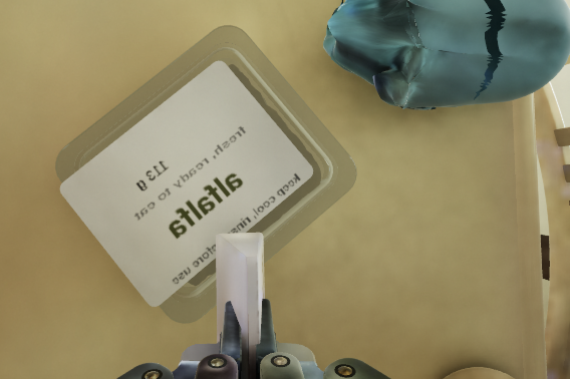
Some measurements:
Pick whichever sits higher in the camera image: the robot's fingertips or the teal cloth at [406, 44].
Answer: the teal cloth at [406, 44]
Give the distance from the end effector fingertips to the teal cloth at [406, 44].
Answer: 16.5 cm
